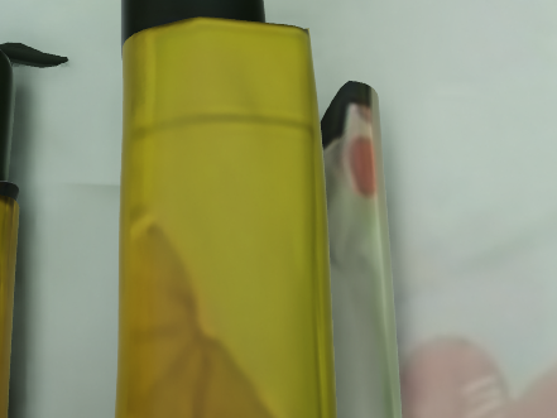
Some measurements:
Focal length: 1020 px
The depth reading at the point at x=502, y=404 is 32.7 centimetres.
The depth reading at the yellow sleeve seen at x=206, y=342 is 21.1 centimetres.
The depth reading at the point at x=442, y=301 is 33.4 centimetres.
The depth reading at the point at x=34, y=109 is 33.9 centimetres.
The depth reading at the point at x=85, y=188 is 33.3 centimetres.
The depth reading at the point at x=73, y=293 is 32.3 centimetres.
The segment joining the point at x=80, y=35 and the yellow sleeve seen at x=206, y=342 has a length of 17.1 centimetres.
